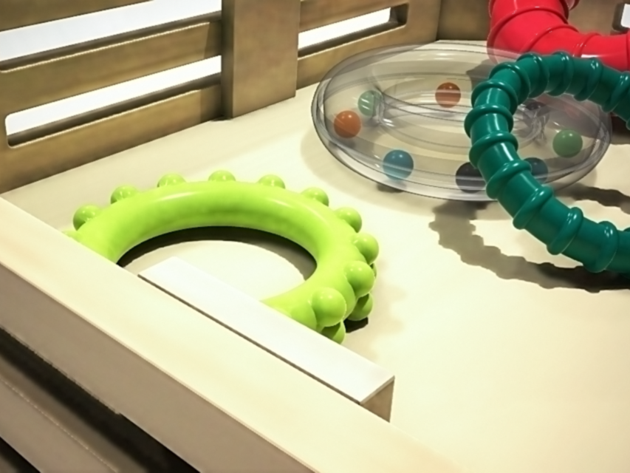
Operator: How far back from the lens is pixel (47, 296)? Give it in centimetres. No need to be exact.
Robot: 8 cm
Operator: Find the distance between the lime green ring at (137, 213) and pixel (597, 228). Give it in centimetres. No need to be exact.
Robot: 10 cm
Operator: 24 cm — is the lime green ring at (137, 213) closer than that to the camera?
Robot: yes
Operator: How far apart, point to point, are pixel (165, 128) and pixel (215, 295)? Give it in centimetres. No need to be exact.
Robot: 17 cm
